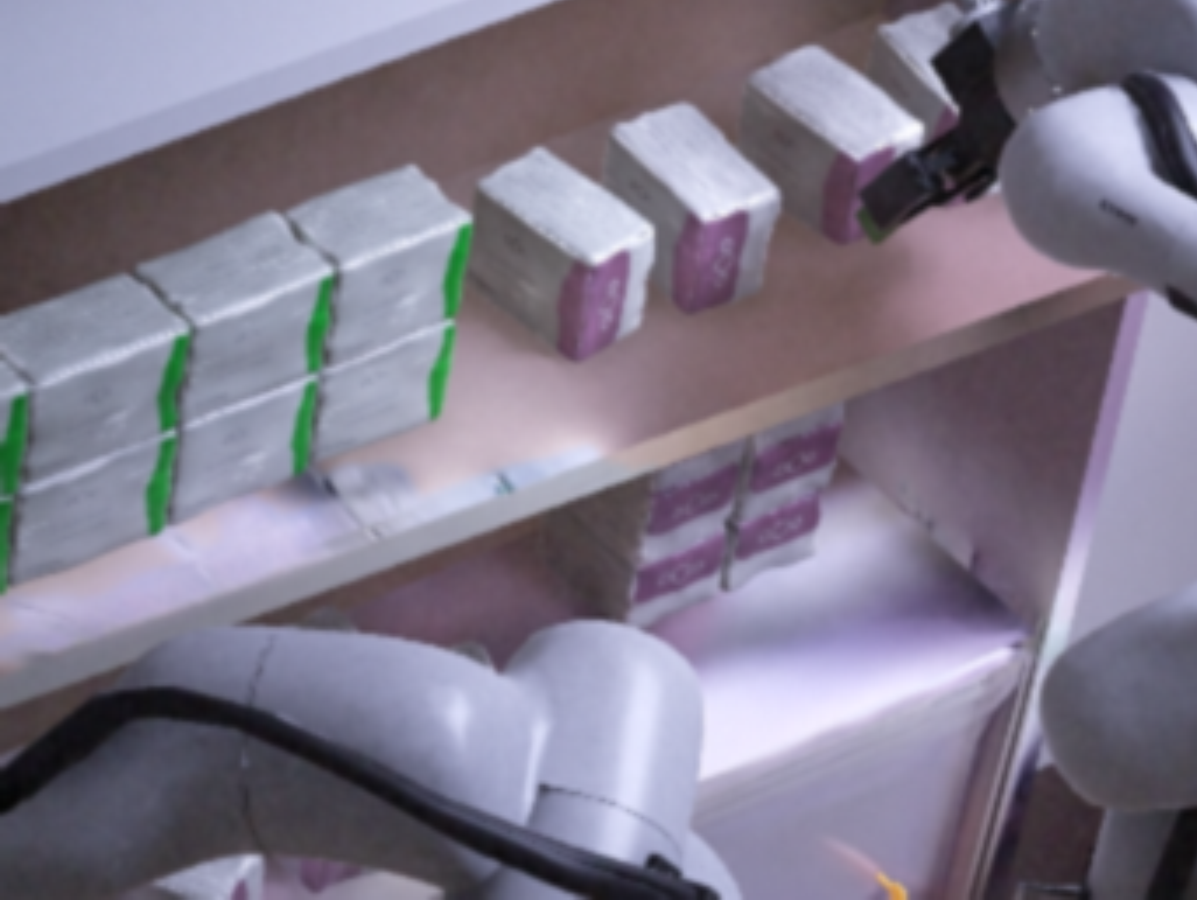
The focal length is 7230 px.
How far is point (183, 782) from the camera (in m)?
3.42
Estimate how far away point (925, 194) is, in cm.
419.7
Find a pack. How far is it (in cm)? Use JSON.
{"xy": [810, 453], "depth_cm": 458.9}
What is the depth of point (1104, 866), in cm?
420.8
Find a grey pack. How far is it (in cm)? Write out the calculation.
Position in the image: (82, 344)
Opposite edges: (65, 294), (119, 448)
Span in the image = √((119 - 65)² + (448 - 294)²) = 163 px
Real span ≈ 9.1 cm
Distance from the camera = focal length × real span / span in the image = 7230 × 9.1 / 163 = 403.6 cm
